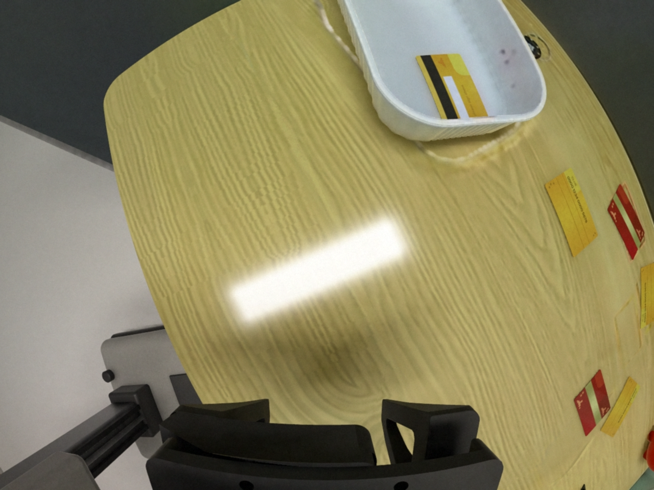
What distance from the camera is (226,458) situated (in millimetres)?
72

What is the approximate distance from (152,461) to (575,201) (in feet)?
1.293

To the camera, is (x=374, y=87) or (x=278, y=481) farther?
(x=374, y=87)

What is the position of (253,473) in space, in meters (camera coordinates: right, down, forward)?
(-0.019, 0.059, 0.061)

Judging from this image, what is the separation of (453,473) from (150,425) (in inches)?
38.90

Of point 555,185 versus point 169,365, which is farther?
point 169,365

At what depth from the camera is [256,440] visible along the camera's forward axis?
0.262 feet

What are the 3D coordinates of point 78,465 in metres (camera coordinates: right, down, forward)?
(-0.447, 0.398, 0.315)

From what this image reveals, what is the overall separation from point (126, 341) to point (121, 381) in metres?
0.148

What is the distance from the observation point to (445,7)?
26.9cm

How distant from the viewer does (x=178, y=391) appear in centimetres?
77.9

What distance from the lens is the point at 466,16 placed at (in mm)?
258

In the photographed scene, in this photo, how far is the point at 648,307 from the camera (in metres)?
0.252

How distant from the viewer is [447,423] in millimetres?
89

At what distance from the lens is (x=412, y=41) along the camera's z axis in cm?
26.5

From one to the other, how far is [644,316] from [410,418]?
17.07 inches

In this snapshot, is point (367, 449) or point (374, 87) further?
point (374, 87)
